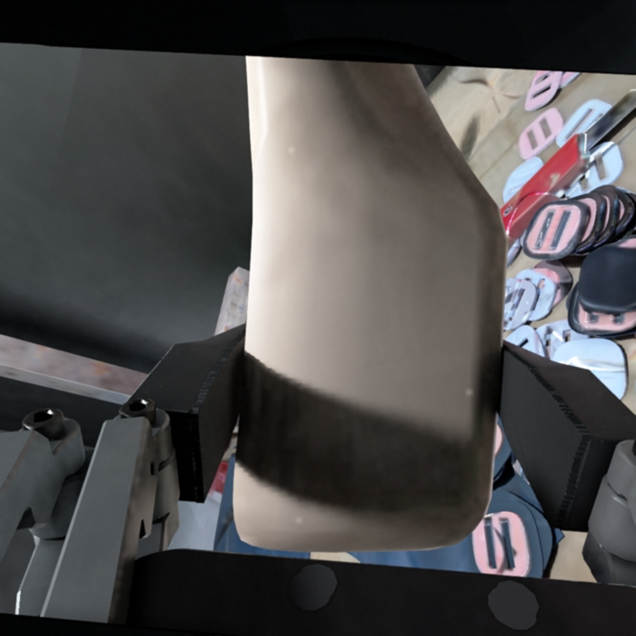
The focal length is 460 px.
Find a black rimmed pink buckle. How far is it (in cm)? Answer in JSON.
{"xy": [591, 237], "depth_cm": 29.7}
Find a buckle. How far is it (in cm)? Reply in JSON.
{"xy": [556, 222], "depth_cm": 32.1}
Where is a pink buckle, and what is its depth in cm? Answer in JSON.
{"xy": [539, 87], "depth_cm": 42.8}
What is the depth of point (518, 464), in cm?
30.6
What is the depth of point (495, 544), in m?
0.302
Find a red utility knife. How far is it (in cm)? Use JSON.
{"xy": [567, 168], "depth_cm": 34.8}
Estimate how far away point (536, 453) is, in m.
0.091
